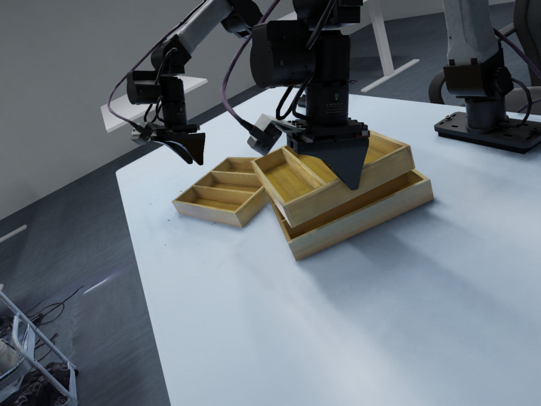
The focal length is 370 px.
camera range to the trolley at (18, 336) - 157.8 cm
camera range to pixel (498, 42) - 59.8 cm
camera range to the wooden utensil box at (212, 201) - 91.6 cm
camera range to pixel (222, 22) - 99.1 cm
